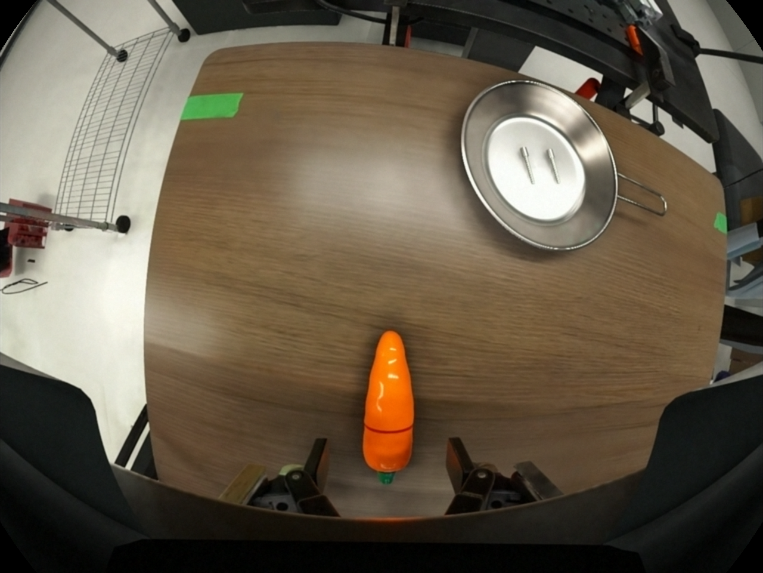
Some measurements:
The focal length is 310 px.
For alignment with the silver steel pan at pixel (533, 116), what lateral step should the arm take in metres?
0.120 to the right
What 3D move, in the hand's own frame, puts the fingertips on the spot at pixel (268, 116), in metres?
0.093 to the left / 0.227 up / 0.045 forward
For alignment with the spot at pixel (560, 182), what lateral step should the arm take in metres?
0.137 to the right
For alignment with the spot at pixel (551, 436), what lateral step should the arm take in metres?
0.141 to the right
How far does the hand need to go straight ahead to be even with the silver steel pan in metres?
0.044
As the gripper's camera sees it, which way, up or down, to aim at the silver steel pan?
up
